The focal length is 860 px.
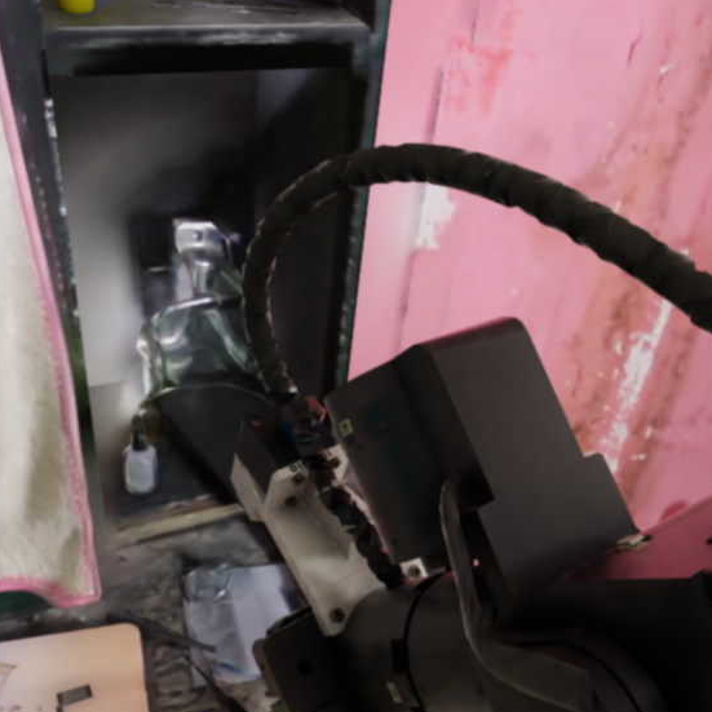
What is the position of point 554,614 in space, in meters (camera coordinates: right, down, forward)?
(0.047, 0.061, 0.199)

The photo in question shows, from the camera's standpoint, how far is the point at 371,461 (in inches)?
10.31

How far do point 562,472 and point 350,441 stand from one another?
65 mm

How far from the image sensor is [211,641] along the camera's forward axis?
45.5 cm

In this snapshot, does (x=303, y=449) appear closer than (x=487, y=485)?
No

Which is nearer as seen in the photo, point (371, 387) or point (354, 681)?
point (371, 387)

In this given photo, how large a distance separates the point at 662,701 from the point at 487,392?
96 millimetres

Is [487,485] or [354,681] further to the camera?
[354,681]

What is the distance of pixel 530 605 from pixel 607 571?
0.086 feet

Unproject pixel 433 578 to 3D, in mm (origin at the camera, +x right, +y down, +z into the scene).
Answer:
(28, 81, 304)

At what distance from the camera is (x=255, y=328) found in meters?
0.307

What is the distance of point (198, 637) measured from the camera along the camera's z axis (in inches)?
17.97

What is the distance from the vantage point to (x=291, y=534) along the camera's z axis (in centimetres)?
34.3

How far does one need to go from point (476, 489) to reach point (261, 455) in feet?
0.427

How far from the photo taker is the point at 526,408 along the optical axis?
9.71 inches

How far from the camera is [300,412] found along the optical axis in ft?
1.069

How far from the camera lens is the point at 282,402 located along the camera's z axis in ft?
1.062
